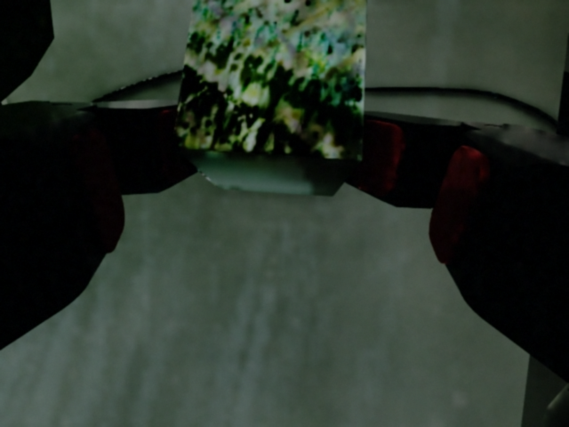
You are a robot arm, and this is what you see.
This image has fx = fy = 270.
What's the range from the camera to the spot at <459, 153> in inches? 3.2
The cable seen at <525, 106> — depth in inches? 10.8
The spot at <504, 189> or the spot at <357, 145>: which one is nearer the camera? spot at <504, 189>
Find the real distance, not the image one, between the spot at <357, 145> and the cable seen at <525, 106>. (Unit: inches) 10.8
